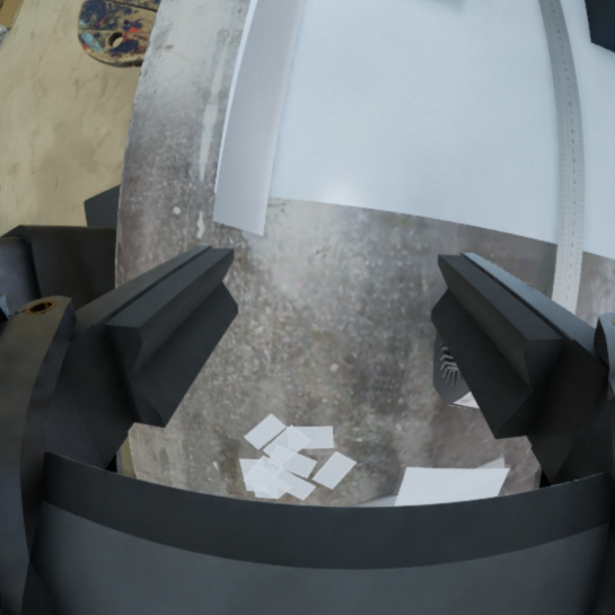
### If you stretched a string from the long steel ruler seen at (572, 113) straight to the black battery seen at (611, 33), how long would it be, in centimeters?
Around 12.5 cm

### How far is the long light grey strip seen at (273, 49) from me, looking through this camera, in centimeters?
Around 24.1 cm

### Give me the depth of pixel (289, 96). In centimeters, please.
Around 25.1 cm

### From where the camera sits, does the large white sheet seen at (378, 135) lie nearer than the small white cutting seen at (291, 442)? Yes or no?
Yes

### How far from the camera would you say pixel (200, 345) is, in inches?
Around 3.2 in

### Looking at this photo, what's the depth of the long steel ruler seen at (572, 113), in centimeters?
Around 22.1 cm

